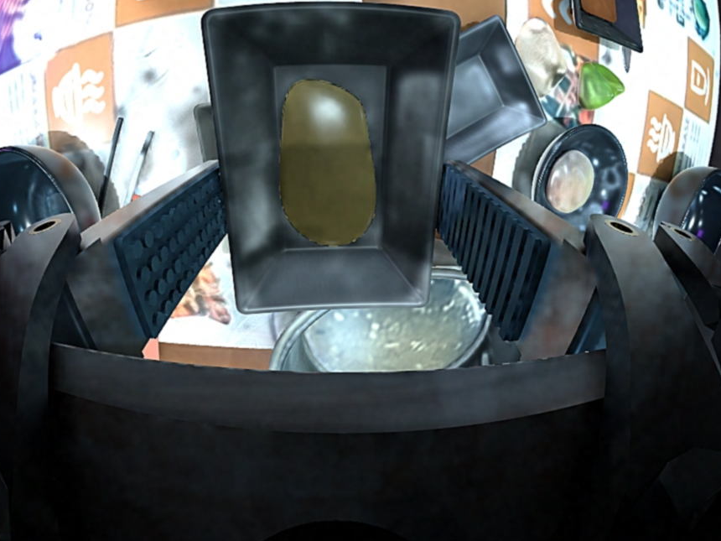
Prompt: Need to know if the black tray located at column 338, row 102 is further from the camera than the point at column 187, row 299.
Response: no

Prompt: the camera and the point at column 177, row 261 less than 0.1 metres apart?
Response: yes

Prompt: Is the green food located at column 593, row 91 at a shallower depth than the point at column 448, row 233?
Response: no

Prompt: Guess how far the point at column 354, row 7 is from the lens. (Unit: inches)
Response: 2.5 inches

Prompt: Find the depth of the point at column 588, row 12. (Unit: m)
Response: 0.129 metres

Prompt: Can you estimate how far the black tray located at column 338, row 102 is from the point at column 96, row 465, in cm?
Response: 9.8 centimetres

